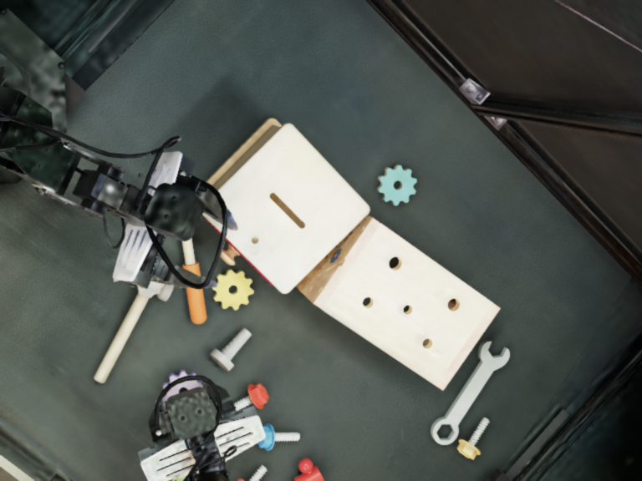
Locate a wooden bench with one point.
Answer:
(348,272)

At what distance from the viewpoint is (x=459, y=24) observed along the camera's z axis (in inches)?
50.41

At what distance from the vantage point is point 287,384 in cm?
146.6

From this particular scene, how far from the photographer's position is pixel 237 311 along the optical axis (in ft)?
4.70

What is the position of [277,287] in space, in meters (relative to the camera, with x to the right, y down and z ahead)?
(-0.052, 0.057, 1.321)

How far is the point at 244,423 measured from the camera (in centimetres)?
130.8

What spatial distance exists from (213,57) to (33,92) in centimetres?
22.5

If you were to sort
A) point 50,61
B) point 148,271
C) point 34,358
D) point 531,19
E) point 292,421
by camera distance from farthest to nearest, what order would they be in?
point 292,421 → point 34,358 → point 50,61 → point 148,271 → point 531,19

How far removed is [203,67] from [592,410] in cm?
72.7

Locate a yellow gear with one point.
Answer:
(232, 276)

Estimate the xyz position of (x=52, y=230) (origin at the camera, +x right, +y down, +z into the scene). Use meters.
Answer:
(-0.332, -0.013, 1.359)

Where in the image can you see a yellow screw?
(463, 448)

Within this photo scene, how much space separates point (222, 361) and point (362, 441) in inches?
9.50

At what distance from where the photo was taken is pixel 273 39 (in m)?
1.38

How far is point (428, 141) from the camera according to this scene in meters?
1.46

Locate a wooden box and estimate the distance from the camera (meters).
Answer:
(280, 235), 1.311 meters

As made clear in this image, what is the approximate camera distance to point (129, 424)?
142.4 centimetres

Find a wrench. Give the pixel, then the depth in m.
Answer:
(483,373), 1.520 m

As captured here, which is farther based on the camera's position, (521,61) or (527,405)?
(527,405)

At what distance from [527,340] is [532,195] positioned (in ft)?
0.67

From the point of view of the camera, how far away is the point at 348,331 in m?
1.47

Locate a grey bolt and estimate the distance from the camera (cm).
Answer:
(233, 346), 141.8 cm

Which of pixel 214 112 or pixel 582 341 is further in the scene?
pixel 582 341
